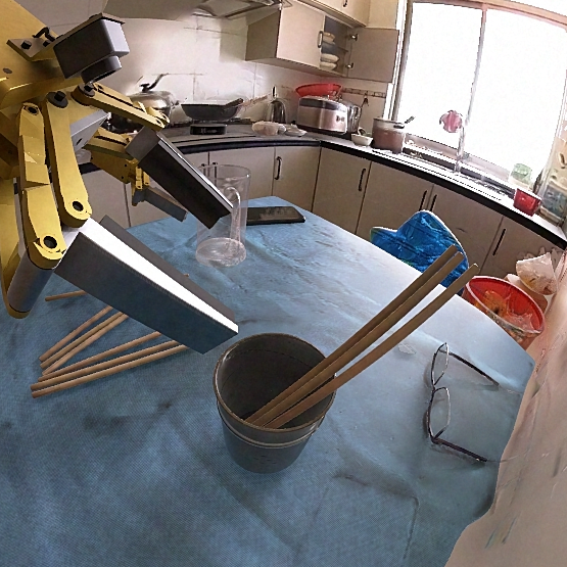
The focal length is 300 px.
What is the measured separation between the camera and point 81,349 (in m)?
0.288

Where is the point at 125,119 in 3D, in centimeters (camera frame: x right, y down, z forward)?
(-66.7, -72.0, 101.5)

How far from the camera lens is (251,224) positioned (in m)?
0.607

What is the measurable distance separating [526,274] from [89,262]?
45.09 inches

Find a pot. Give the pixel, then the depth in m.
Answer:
(389, 141), 1.646 m

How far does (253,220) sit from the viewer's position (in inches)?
24.00

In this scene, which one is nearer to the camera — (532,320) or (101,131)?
(101,131)

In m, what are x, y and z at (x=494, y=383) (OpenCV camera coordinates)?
(0.291, 0.131, 0.317)

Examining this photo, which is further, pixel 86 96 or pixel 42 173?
pixel 86 96

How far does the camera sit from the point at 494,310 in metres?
0.764

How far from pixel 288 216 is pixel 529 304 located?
729 millimetres

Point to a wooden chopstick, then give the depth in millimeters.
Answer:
[413,326], 150 millimeters

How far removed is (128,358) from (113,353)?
22mm

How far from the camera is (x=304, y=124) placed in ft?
5.412

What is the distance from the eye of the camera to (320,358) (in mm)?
209

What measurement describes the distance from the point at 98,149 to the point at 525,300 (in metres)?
0.978

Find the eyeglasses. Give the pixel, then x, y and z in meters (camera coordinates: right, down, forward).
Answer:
(442, 408), at (0.166, 0.125, 0.256)

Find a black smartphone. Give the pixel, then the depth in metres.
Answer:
(257,215), 0.635 metres

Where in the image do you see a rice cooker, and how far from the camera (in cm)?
[334, 123], 160.9 cm

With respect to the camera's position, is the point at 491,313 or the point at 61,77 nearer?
the point at 61,77

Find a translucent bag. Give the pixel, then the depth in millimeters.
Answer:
(541, 279), 744 millimeters

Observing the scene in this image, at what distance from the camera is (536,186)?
3.622 ft

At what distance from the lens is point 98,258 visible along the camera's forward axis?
79 millimetres
